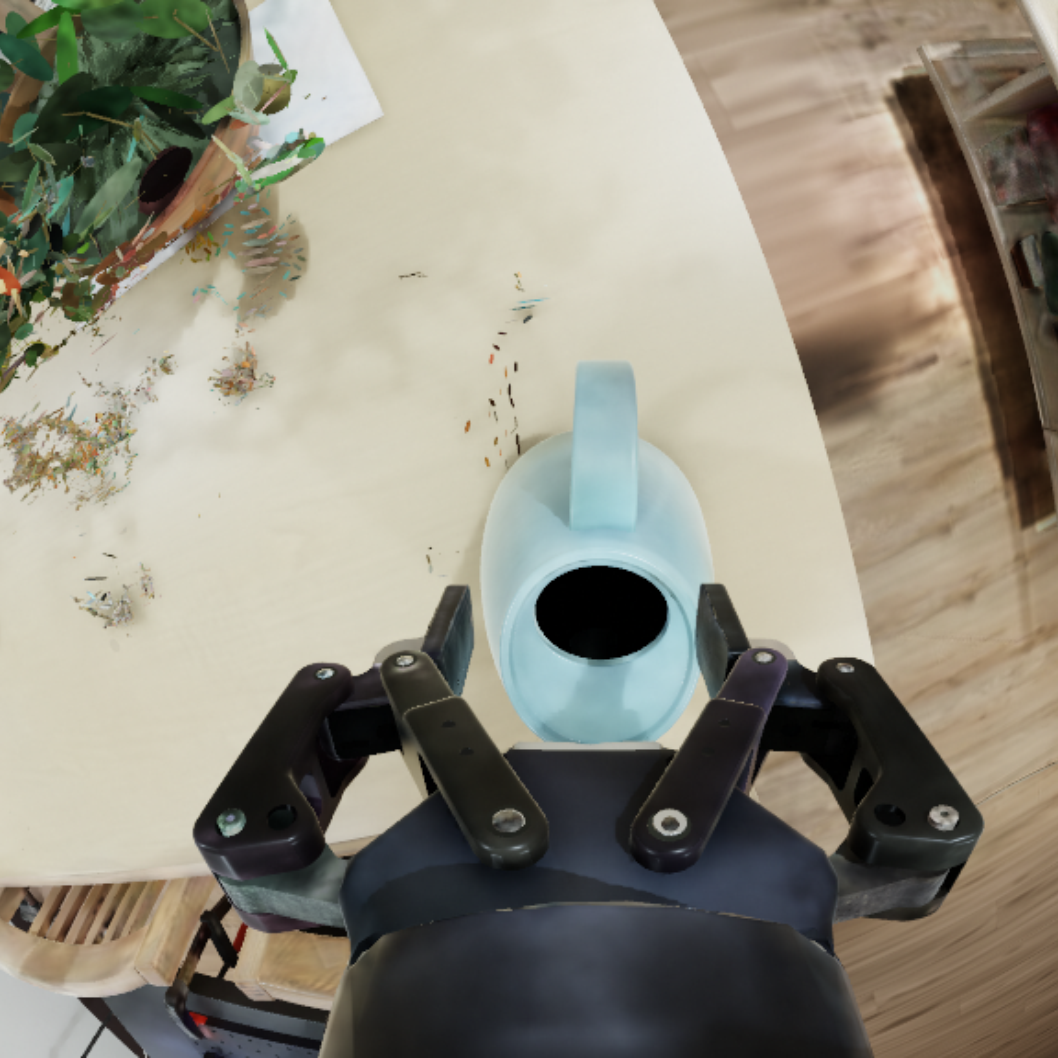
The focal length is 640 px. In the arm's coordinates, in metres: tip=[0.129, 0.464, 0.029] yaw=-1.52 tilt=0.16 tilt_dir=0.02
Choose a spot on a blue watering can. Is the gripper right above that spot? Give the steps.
Blue watering can: at (570, 592)
Spot straight below the gripper: (583, 558)
Gap right in the image ≈ -0.007 m
Gap up in the image ≈ -0.071 m
Image right, in the arm's axes = (cos(yaw), sin(yaw)) = (cos(-1.52), sin(-1.52)) = (0.051, -0.999)
Image up, in the arm's axes = (-sin(yaw), cos(yaw)) = (0.999, 0.051)
Move = gap right · image right + gap up · image up = -0.007 · (0.051, -0.999) + (-0.071) · (0.999, 0.051) = (-0.071, 0.003) m
Target = tip + move = (0.129, 0.464) + (-0.071, 0.003) = (0.058, 0.467) m
Distance to move = √((-0.071)² + 0.003²) = 0.071 m
Lined up (within 0.02 m)? 0.071 ≥ 0.02, so no
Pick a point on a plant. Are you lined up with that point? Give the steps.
Plant: at (65, 160)
Spot straight below the gripper: (583, 558)
Gap right in the image ≈ -0.234 m
Gap up in the image ≈ 0.183 m
Image right, in the arm's axes = (cos(yaw), sin(yaw)) = (cos(-1.52), sin(-1.52)) = (0.051, -0.999)
Image up, in the arm's axes = (-sin(yaw), cos(yaw)) = (0.999, 0.051)
Move = gap right · image right + gap up · image up = -0.234 · (0.051, -0.999) + 0.183 · (0.999, 0.051) = (0.171, 0.243) m
Target = tip + move = (0.129, 0.464) + (0.171, 0.243) = (0.300, 0.707) m
Distance to move = √(0.171² + 0.243²) = 0.297 m
Lined up (within 0.02 m)? 0.297 ≥ 0.02, so no
